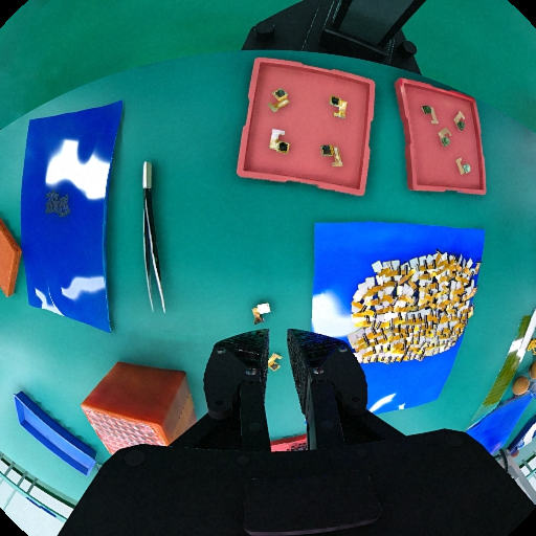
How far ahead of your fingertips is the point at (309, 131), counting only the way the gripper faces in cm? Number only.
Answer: 1.8
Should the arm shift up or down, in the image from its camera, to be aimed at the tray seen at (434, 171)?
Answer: up
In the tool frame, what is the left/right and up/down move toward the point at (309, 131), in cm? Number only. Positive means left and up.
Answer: (-2.4, 15.0)
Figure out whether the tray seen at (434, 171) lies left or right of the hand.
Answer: right
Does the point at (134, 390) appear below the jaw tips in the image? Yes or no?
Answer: Yes.
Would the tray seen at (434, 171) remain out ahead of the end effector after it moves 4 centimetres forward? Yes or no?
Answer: No.
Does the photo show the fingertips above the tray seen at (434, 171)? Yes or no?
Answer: No.
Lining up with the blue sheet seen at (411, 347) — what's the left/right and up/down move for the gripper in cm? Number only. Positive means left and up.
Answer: (-14.4, -4.2)
